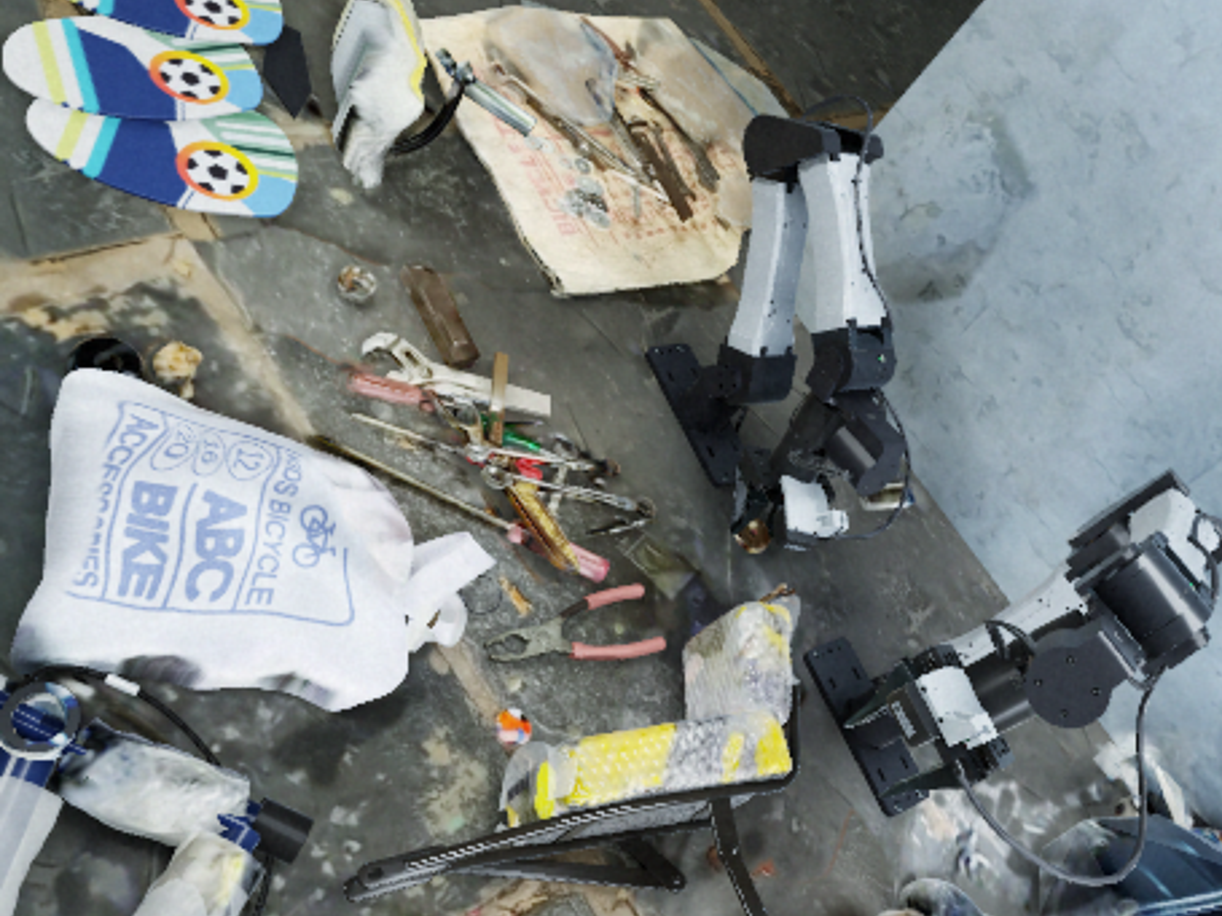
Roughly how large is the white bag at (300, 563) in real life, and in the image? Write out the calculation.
Actual size: about 34.2 cm
Endpoints: (45, 519), (456, 591)
Size in pixels = sqrt((456 - 45)^2 + (591 - 519)^2) = 417 px
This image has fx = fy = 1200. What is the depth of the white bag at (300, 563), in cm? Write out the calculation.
Depth = focal length * actual size / size in pixels = 1200 * 34.2 / 417 = 98.4 cm
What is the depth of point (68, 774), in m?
0.87
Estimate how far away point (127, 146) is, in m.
1.26
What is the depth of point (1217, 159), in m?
1.26
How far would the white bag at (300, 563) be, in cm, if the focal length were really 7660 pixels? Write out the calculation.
Depth = focal length * actual size / size in pixels = 7660 * 34.2 / 417 = 628.2 cm
